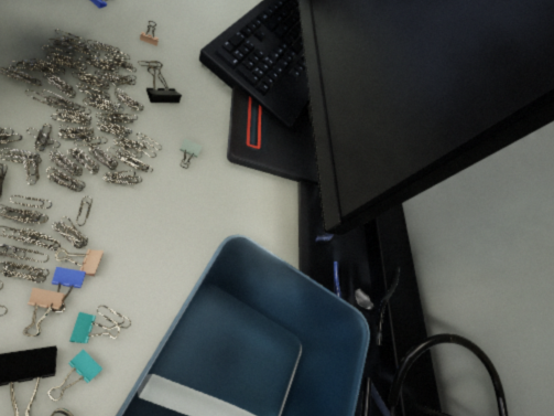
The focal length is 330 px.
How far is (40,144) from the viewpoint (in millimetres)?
289

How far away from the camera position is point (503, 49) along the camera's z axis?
14.7cm

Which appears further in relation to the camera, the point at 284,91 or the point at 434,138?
the point at 284,91

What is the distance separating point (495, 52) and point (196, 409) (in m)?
0.23

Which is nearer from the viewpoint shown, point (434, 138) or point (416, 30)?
point (434, 138)

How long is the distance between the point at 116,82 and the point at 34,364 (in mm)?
273

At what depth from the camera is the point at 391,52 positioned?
0.21 metres

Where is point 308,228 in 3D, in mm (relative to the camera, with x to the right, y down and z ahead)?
(38, 25, 389)

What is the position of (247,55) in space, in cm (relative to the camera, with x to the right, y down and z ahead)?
(-4.1, -20.8, 45.1)

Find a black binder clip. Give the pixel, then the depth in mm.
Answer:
[4,364], 214 mm

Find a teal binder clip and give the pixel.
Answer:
[77, 333]

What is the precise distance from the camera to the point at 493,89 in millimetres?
148

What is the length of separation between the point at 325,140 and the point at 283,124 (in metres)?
0.18

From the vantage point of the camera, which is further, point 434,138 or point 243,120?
point 243,120

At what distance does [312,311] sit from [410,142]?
161 mm

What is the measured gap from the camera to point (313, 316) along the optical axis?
28.3 centimetres

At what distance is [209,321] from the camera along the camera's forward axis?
0.29 m

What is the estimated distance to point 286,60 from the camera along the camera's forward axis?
19.06 inches

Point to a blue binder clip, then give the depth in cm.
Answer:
(77, 276), 25.7 cm

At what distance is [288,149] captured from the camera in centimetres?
42.1
